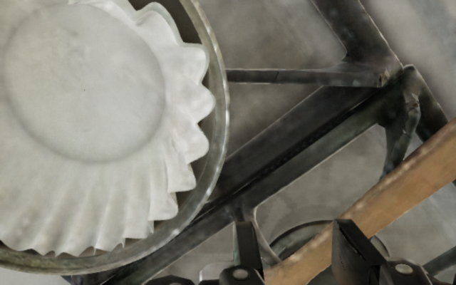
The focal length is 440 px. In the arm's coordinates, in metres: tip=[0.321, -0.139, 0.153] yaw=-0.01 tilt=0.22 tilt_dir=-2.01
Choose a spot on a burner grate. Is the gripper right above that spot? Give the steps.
Burner grate: at (358, 63)
Where the gripper would land: (279, 142)
Error right in the image ≈ 0.042 m
Error up in the image ≈ 0.048 m
Image right, in the arm's axes = (cos(yaw), sin(yaw)) = (cos(-0.01), sin(-0.01)) = (1.000, -0.010)
Image up, in the arm's axes = (-sin(yaw), cos(yaw)) = (0.010, 1.000)
Move = error right × image right + error up × image up = 0.042 × (1.000, -0.010) + 0.048 × (0.010, 1.000) = (0.042, 0.048) m
Target = tip + move = (0.321, -0.139) + (0.042, 0.048) = (0.363, -0.091) m
Distance to move = √(0.042² + 0.048²) = 0.064 m
Lined up (within 0.02 m)? 0.064 ≥ 0.02, so no
